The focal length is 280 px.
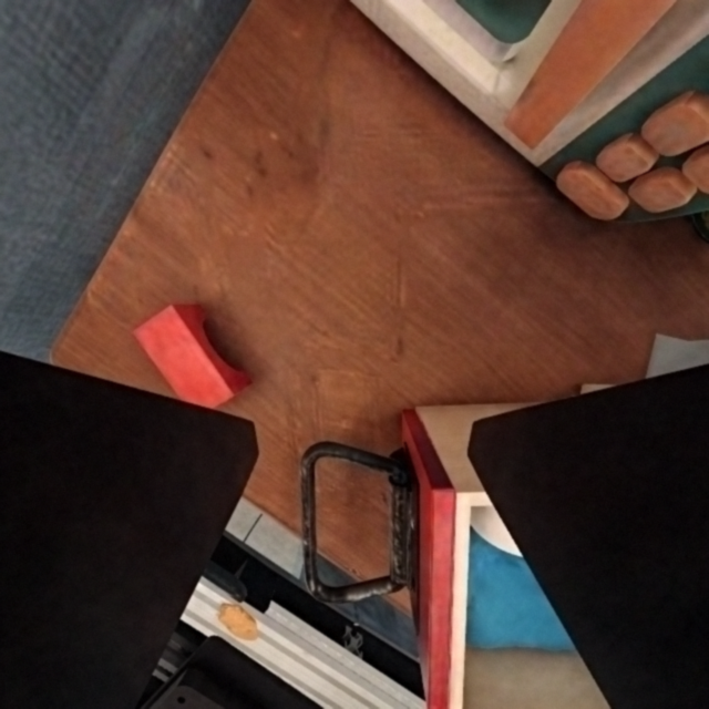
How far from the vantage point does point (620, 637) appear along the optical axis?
0.036m

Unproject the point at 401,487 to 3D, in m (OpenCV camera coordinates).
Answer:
(0.024, 0.069, 0.146)

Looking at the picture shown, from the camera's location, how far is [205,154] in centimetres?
16.5

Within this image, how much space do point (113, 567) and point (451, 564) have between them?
0.381 ft

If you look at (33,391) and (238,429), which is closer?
(33,391)

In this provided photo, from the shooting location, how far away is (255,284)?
17.7 cm

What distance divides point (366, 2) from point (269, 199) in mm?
99

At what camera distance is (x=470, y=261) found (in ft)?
0.559

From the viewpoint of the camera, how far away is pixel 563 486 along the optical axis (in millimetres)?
45

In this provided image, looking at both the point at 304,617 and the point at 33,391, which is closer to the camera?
the point at 33,391

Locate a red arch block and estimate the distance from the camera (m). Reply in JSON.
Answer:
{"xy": [178, 365], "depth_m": 0.159}

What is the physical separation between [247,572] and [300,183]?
11.79 inches

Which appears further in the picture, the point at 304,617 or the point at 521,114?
the point at 304,617

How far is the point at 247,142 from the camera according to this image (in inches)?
6.43

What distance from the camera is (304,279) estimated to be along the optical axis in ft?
0.576

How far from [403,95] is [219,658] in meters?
0.405

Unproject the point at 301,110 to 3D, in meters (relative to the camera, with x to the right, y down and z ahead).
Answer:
(-0.030, -0.138, 0.159)

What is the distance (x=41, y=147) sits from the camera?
6.72 inches
